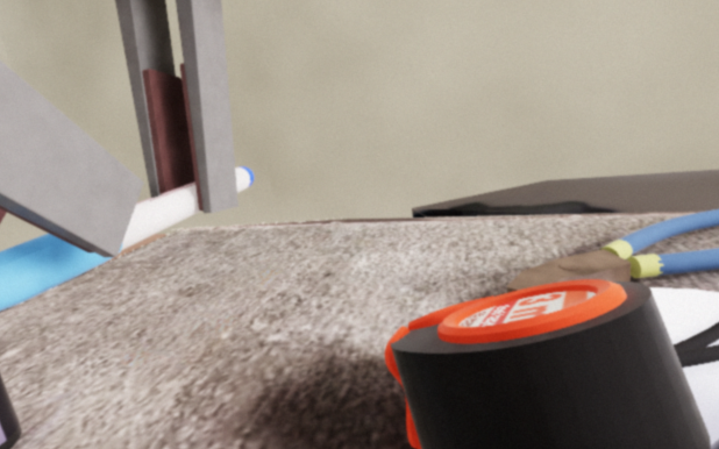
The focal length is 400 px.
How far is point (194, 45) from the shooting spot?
0.454 ft

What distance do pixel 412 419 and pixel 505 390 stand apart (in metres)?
0.05

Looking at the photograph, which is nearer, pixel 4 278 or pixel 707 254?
pixel 4 278

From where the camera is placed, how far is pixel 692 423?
0.09m

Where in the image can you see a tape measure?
(555, 406)

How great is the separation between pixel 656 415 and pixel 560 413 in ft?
0.07

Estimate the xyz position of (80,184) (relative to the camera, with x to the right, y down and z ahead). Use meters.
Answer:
(-0.058, -0.008, 0.081)

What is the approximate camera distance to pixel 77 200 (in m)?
0.08

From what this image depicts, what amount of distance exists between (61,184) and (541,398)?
10.9 centimetres

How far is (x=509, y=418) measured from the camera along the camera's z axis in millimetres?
94

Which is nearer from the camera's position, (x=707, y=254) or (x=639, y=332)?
(x=639, y=332)

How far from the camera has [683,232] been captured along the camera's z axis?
11.06 inches

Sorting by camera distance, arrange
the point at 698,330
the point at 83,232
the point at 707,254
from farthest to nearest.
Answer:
the point at 707,254
the point at 698,330
the point at 83,232

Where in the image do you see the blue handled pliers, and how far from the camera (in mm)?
(560,270), 230 mm

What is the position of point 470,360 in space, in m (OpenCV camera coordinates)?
(0.026, 0.032, 0.098)

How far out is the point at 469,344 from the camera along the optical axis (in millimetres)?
104

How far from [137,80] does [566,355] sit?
161 millimetres

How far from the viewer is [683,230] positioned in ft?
0.92

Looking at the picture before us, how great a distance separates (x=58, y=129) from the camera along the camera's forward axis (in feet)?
0.25
